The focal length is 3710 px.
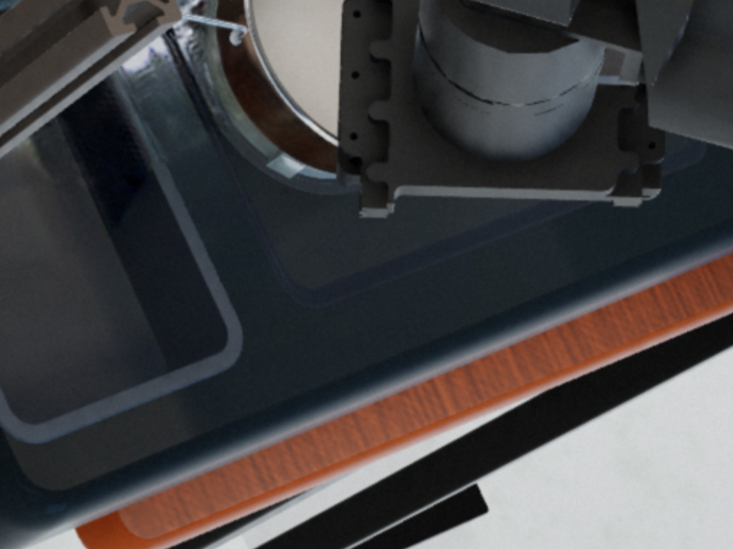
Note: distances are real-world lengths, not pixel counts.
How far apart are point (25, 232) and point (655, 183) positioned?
0.218 metres

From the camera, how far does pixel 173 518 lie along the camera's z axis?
48.69 inches

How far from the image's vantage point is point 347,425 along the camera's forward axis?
4.238 ft

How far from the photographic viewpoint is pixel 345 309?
1.253 m

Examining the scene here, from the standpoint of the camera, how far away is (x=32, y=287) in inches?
48.25

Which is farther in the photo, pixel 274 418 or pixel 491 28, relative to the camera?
pixel 274 418

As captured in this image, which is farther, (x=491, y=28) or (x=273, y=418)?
(x=273, y=418)

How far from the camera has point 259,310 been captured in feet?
4.043

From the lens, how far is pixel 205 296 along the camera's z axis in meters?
1.224

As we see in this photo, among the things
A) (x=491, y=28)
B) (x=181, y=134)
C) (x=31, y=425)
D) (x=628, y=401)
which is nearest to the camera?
(x=491, y=28)

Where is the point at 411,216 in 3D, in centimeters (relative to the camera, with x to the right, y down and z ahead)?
(1.6, -2.0, 128.8)

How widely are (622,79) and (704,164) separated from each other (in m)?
0.314

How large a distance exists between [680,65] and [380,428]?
11.49 inches

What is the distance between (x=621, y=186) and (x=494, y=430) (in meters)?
0.595

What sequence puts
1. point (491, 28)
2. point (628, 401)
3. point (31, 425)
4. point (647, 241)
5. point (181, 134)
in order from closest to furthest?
point (491, 28) → point (31, 425) → point (181, 134) → point (647, 241) → point (628, 401)

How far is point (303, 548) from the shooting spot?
185.9 centimetres

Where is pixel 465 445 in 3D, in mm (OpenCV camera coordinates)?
(47, 81, 1750)

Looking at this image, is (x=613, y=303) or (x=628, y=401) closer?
(x=613, y=303)

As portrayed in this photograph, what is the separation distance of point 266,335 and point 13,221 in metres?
0.092

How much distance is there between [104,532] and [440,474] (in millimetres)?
556

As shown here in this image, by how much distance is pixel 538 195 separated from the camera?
3.756ft

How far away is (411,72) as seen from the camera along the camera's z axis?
114.8cm

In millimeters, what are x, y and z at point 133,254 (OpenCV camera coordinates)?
(-78, -7, 1245)
